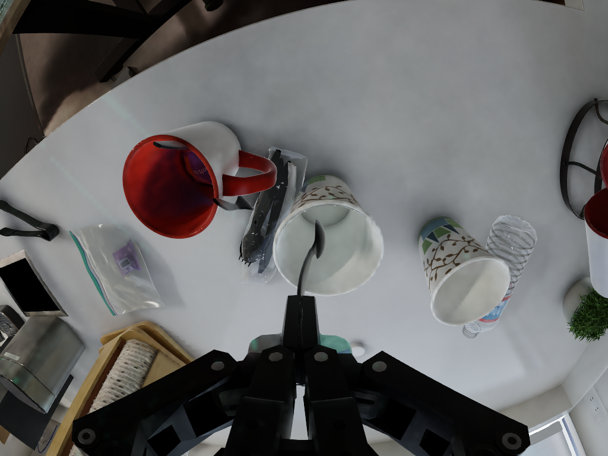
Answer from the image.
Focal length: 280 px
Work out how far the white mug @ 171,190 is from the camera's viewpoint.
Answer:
265 mm
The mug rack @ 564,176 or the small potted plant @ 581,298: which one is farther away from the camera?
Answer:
the small potted plant
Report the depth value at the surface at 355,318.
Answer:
408 mm
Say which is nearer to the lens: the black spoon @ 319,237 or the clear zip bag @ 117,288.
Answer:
the black spoon
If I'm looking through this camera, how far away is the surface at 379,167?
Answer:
298 mm
